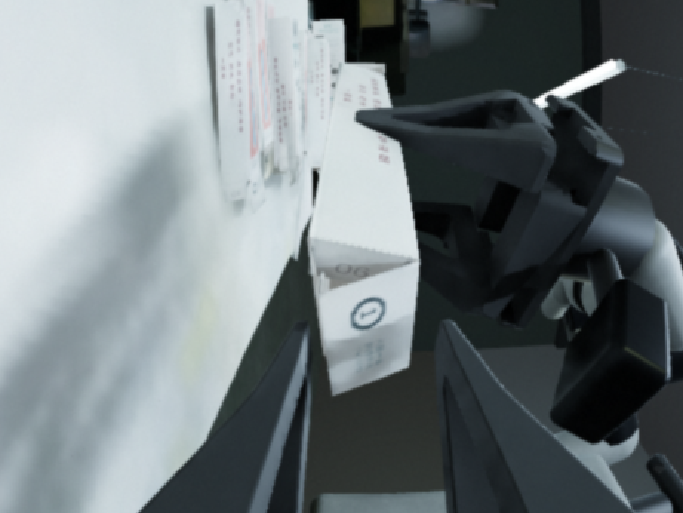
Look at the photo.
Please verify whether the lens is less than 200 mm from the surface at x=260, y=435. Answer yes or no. yes
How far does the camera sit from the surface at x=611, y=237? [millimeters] 156 mm, roughly.
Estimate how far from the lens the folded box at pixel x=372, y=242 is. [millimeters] The camera is 104 mm from the folded box at pixel x=372, y=242.
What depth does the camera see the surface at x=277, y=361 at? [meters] About 0.092 m from the camera.
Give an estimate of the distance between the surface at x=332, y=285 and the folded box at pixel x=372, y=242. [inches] roughly 2.1 in
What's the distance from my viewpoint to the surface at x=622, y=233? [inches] Roughly 6.1 in.
